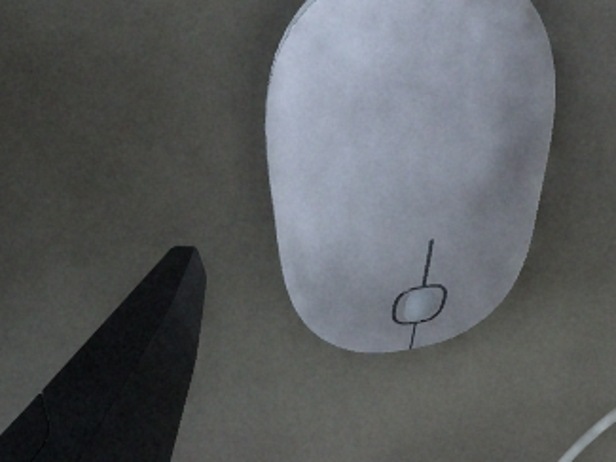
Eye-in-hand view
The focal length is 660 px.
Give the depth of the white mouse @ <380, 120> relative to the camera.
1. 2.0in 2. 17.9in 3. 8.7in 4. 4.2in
4
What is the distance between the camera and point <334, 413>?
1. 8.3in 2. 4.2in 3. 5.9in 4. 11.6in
1
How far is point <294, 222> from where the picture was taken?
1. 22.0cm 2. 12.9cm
2
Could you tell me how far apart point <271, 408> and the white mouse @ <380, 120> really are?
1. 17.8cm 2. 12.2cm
2
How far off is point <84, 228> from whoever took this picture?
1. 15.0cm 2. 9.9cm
1
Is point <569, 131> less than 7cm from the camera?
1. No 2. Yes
1
